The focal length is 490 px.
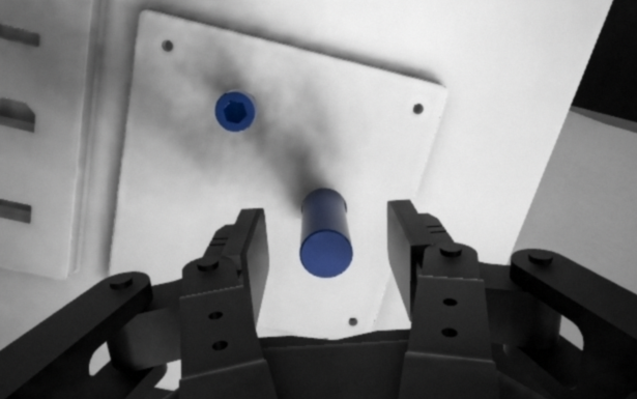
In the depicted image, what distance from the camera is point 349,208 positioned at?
18.6 cm

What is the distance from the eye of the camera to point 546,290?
0.10m

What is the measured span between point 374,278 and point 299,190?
0.156 ft

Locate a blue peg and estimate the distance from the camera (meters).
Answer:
(325, 209), 0.162 meters

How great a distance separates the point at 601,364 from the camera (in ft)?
0.29

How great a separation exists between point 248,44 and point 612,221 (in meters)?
0.84

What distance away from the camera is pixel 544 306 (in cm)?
10.4

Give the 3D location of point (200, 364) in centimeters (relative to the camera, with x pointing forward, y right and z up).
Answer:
(7.2, -1.8, -2.4)

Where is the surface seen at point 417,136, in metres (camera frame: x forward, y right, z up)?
(0.178, 0.036, 0.023)

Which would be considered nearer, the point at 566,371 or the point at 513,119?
the point at 566,371

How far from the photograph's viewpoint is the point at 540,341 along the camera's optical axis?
0.352 ft

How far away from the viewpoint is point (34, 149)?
0.584ft

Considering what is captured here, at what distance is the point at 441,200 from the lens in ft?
0.64

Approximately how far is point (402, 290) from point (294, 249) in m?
0.06

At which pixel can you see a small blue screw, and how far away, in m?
(234, 104), 0.159 m

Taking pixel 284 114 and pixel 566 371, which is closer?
pixel 566 371

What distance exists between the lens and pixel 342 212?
0.17 metres

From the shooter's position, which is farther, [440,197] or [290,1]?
[440,197]

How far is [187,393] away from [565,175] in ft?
2.78
